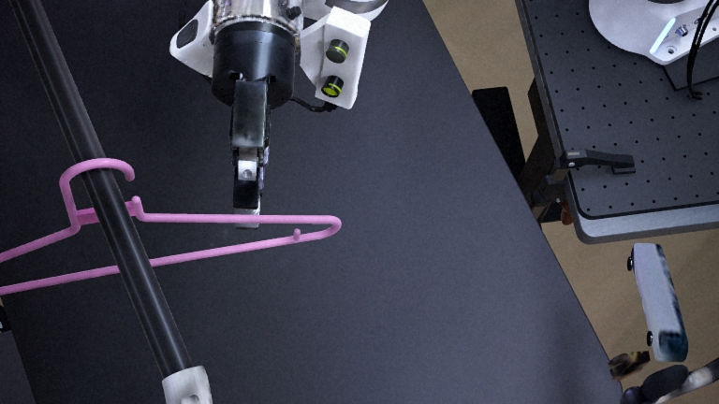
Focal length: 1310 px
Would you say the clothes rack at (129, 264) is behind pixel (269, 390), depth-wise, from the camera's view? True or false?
False
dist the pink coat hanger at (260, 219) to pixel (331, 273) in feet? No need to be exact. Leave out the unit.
2
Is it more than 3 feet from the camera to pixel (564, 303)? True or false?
True
